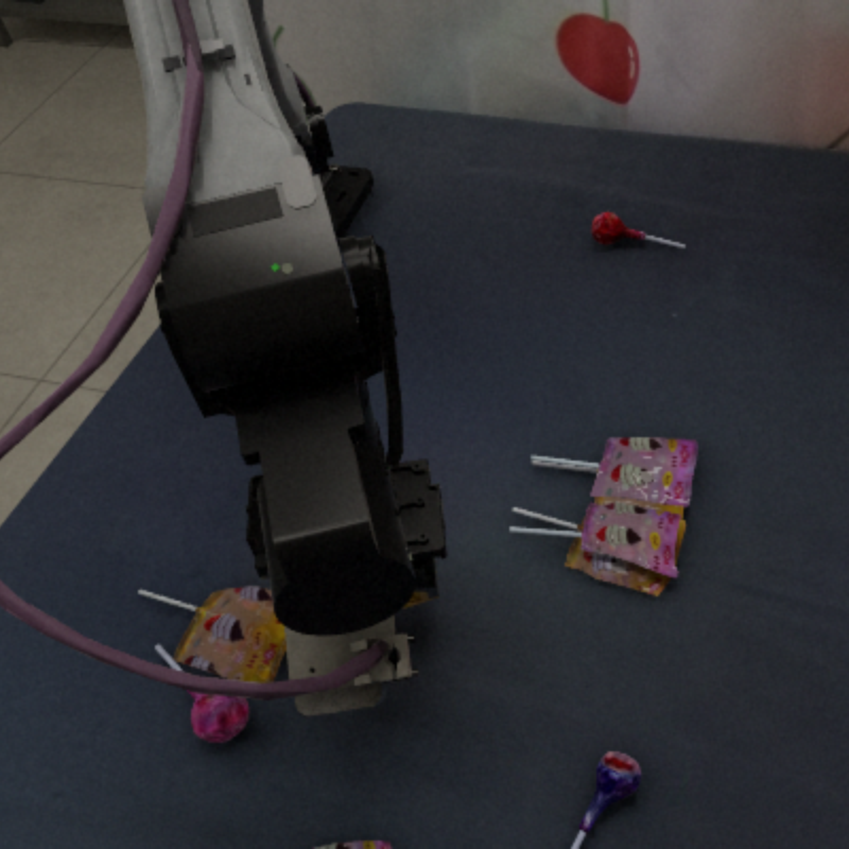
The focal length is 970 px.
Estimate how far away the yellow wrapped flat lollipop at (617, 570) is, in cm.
60.5
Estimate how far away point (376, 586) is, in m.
0.387
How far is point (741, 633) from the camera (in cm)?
57.5
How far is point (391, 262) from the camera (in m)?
0.828
